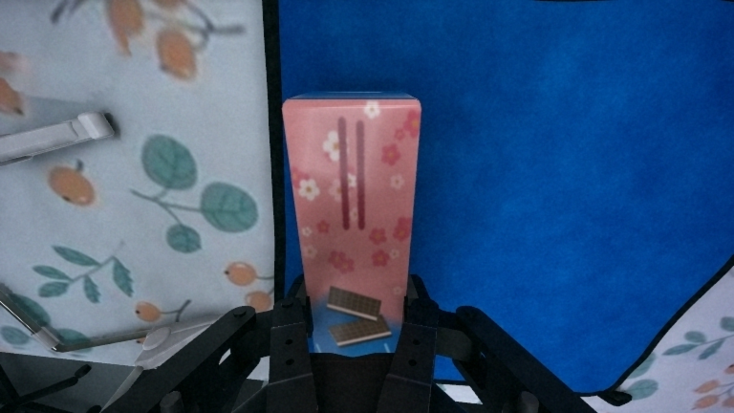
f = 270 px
dist the silver wire stand seen at (156,348) to point (647,178) (centimeters):
33.1
straight-line distance point (315,316) to point (80,46) (centimeters):
17.4
point (670,78) depth estimate (centimeters):
13.2
camera proximity the silver wire stand seen at (156,348) vs point (315,316):
point (315,316)
depth to point (647,178) (centimeters):
15.4
